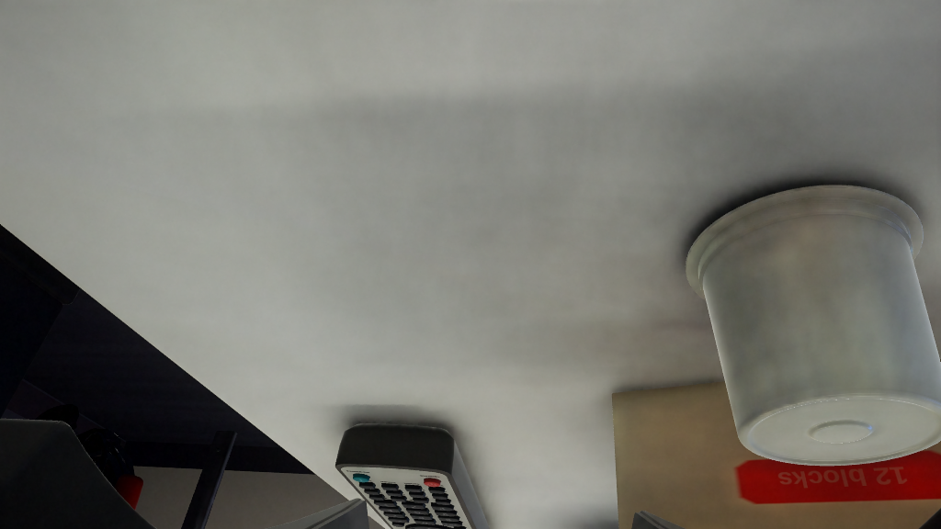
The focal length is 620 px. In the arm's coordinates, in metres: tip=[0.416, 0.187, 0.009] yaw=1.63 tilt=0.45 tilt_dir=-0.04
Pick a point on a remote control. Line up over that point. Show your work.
Remote control: at (408, 467)
Going straight down, the gripper lands at: (512, 319)
Offset right in the picture: about -0.037 m
Offset up in the picture: about -0.089 m
Picture right, in the arm's axes = (cos(yaw), sin(yaw)) = (cos(1.63), sin(1.63)) = (-0.059, 0.998)
Picture up, in the arm's axes = (-sin(yaw), cos(yaw)) = (-0.998, -0.059)
Move = offset right * picture right + offset up * picture up = -0.037 * (-0.059, 0.998) + (-0.089) * (-0.998, -0.059) = (0.091, -0.032) m
Target = tip + move = (0.416, 0.187) + (0.091, -0.032) = (0.507, 0.155) m
Length of the move = sqrt(0.091^2 + (-0.032)^2) = 0.096 m
Lined up already (within 0.02 m)? 0.096 >= 0.02, so no
